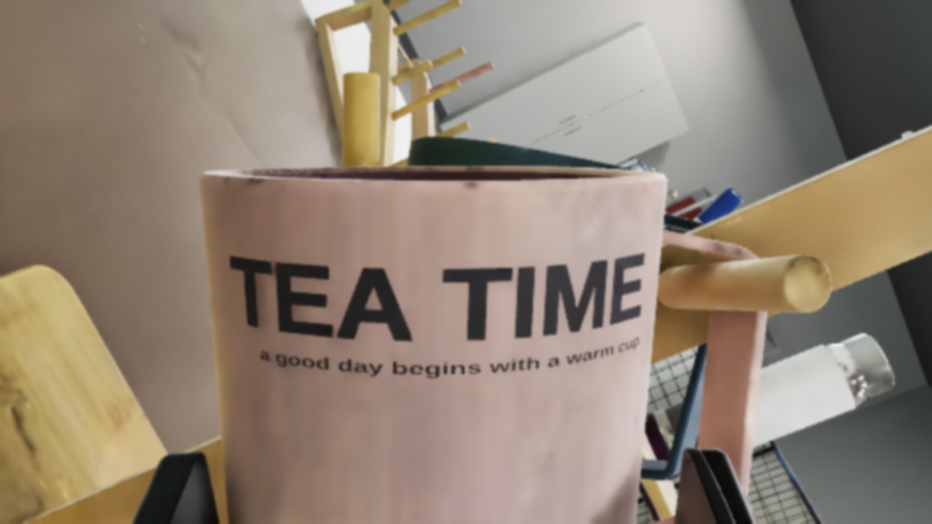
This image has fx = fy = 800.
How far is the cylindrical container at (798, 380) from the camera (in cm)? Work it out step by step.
Real size ≈ 5.8 cm
Edge pixels: (801, 352), (826, 419)
Size in pixels = sqrt((826 - 801)^2 + (419 - 352)^2) = 72 px
Depth = focal length * real size / size in pixels = 800 * 5.8 / 72 = 64.4 cm
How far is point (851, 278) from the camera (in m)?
0.18
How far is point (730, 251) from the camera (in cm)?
16.2
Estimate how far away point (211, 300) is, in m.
0.14
